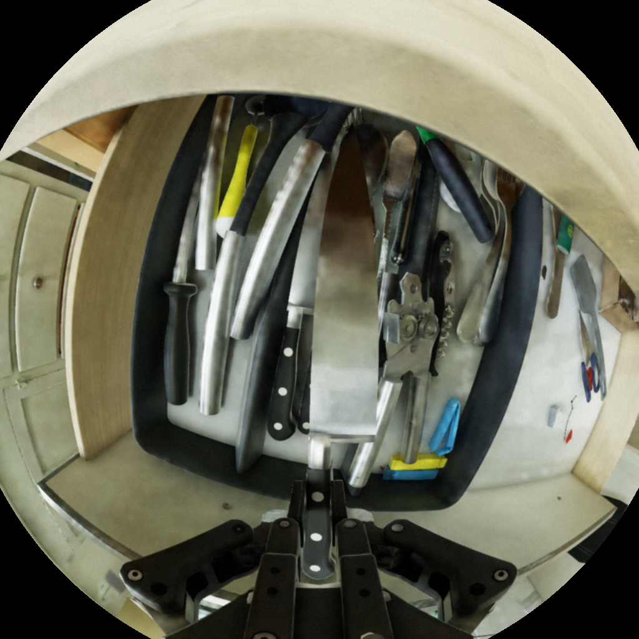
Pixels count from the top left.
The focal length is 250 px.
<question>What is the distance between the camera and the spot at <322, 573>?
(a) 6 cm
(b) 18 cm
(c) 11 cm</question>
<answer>(c) 11 cm</answer>
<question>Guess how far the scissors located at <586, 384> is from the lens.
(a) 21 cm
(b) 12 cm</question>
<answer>(a) 21 cm</answer>
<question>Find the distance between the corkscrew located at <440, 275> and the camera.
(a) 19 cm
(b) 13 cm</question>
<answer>(a) 19 cm</answer>
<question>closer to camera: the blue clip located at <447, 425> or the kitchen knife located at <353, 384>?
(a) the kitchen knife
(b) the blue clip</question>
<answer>(a) the kitchen knife</answer>
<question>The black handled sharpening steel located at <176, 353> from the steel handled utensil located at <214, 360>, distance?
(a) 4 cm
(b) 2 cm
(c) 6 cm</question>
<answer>(a) 4 cm</answer>
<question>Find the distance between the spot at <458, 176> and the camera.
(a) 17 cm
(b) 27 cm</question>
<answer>(a) 17 cm</answer>
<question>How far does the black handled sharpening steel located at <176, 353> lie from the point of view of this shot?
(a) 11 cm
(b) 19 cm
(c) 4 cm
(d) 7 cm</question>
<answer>(b) 19 cm</answer>
